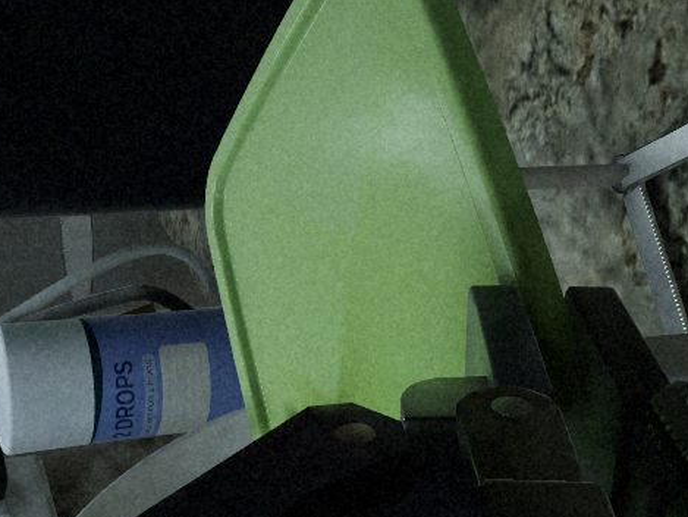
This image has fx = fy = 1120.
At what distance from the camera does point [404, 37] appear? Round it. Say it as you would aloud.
Twenty centimetres

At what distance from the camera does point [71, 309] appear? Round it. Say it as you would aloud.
Fifty-six centimetres

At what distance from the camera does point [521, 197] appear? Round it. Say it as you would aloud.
Seventeen centimetres

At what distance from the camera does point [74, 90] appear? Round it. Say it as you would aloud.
Forty-six centimetres

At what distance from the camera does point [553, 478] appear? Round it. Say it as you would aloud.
Eleven centimetres

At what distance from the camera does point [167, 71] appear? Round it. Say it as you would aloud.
Forty-seven centimetres

